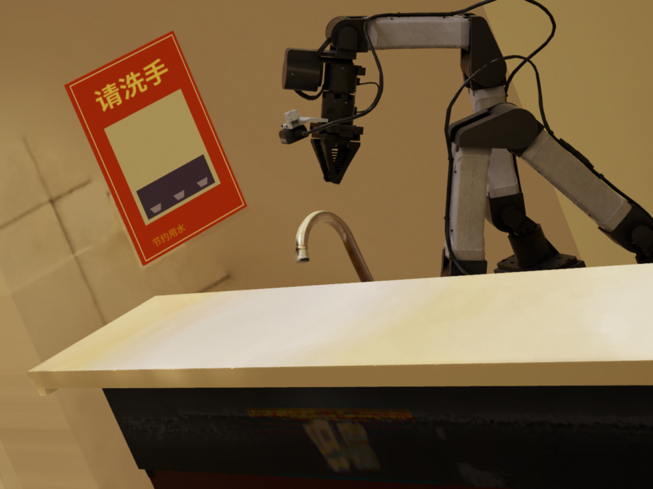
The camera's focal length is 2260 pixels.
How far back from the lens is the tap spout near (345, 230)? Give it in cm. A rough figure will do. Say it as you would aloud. three hundred eighty-five centimetres
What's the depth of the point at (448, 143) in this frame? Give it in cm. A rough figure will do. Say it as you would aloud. three hundred forty-eight centimetres
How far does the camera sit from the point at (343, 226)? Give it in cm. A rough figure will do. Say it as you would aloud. three hundred eighty-five centimetres
